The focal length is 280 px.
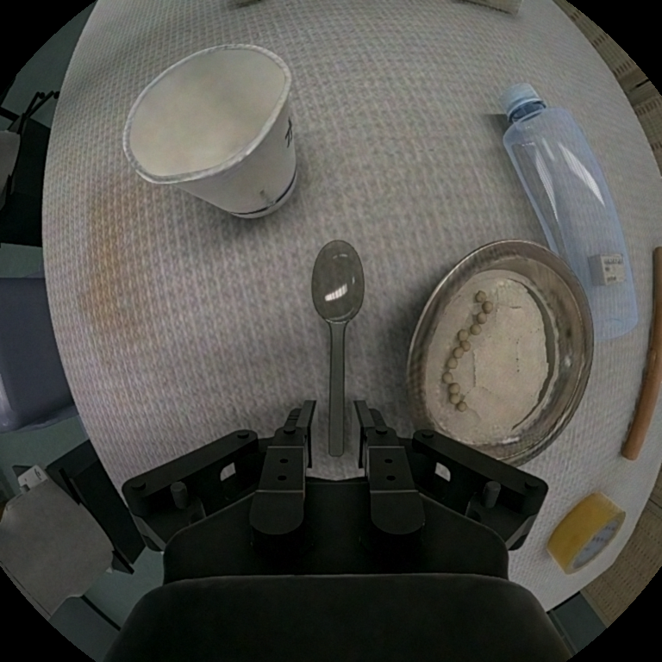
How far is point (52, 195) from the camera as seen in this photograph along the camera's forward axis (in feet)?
0.494

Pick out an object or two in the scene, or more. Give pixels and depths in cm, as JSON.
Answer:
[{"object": "white paper cup", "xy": [227, 105], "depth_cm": 10.8}, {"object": "steel bowl", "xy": [524, 265], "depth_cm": 12.9}, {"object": "smoky clear spoon", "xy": [334, 260], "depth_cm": 15.5}, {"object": "translucent blue bottle", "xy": [541, 167], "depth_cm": 11.3}]

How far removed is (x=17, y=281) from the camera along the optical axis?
0.208 meters

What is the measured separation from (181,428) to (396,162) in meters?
0.231

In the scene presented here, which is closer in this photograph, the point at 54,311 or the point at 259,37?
the point at 259,37

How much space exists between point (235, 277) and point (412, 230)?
0.362 ft

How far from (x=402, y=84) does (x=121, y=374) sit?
0.981 feet

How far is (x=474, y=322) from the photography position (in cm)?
14.1

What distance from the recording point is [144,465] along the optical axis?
0.178 metres

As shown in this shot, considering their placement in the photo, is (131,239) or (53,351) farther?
(53,351)

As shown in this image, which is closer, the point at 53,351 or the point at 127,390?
the point at 127,390

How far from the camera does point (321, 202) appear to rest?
0.507 feet

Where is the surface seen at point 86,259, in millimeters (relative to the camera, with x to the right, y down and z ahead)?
(-196, -57, 159)

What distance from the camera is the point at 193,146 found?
0.119 metres

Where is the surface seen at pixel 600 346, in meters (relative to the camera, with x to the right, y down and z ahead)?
(0.235, 0.014, 0.163)

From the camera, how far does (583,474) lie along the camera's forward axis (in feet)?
0.586

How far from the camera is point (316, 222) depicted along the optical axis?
156 mm

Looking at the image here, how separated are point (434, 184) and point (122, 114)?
26.7 centimetres
